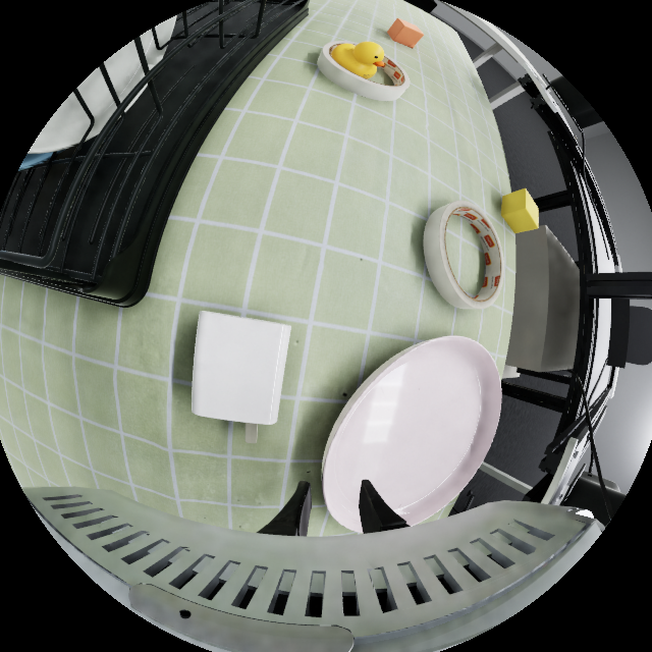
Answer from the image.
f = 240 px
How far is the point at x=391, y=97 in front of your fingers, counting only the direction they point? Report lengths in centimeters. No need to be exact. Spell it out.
Three centimetres.

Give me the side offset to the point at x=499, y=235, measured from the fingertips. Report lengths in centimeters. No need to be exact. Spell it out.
Right: eighteen centimetres.

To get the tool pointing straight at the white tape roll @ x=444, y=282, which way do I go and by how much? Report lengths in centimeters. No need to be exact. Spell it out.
Right: eight centimetres, up: thirteen centimetres.

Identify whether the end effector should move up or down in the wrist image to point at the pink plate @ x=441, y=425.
Up.

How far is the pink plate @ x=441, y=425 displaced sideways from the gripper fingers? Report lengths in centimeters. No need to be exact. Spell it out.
Right: ten centimetres.

